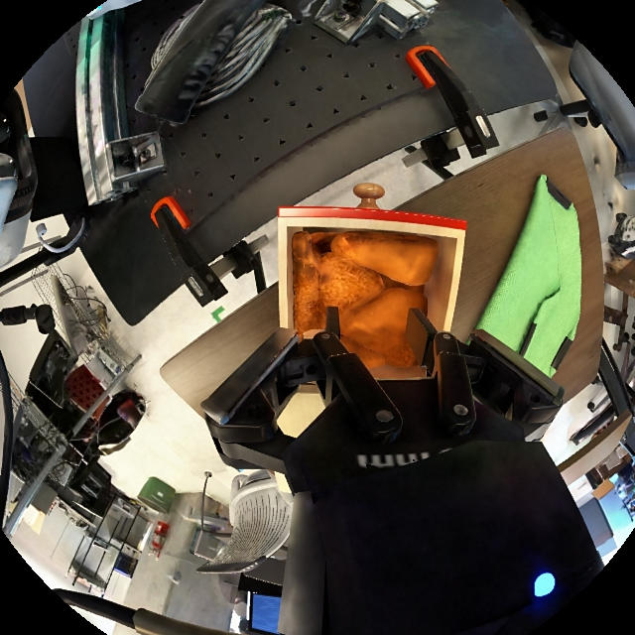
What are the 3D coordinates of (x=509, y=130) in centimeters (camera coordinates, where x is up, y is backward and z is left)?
(74.2, -65.0, -76.2)

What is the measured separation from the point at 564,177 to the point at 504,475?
0.339m

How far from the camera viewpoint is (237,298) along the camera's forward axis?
3.418 ft

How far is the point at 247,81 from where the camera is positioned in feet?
0.488

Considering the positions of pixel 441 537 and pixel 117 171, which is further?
pixel 117 171

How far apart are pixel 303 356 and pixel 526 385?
0.325ft

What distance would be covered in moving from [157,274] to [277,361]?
223 millimetres

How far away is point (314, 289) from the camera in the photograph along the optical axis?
173 mm

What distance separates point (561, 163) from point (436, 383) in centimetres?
30.9

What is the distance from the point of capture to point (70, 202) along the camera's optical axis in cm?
18.2

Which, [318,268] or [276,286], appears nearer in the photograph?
[318,268]

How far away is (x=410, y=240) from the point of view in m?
0.166

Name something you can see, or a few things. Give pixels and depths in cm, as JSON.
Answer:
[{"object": "green cloth", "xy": [525, 289], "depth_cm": 22.9}]

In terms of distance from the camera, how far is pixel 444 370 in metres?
0.088

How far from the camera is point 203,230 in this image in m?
0.224

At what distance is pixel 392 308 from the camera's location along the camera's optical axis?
17.8 centimetres

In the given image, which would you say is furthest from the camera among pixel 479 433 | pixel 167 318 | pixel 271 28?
pixel 167 318

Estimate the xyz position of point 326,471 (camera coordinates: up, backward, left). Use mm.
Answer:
(-40, -61, -2)
